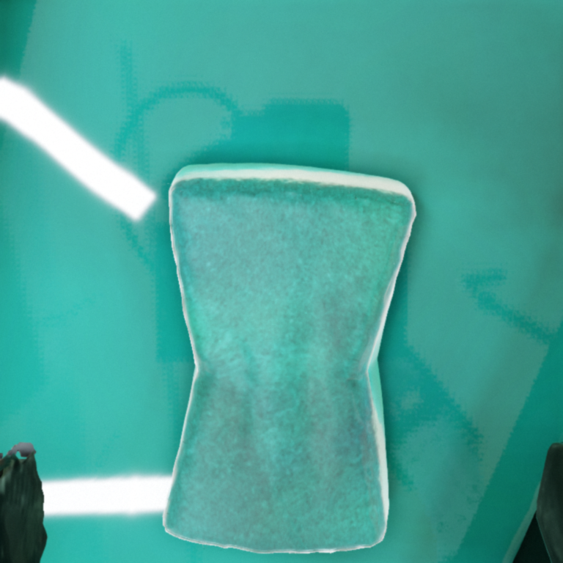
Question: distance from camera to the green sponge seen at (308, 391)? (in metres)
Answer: 0.125 metres

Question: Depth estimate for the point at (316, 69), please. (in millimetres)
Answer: 126 millimetres

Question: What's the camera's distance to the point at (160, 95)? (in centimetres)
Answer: 12.7 centimetres

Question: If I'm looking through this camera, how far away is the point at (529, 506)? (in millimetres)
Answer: 147 millimetres

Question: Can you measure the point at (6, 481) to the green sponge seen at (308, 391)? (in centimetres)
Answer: 6.9 centimetres

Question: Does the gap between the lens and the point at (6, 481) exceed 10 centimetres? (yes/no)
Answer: No

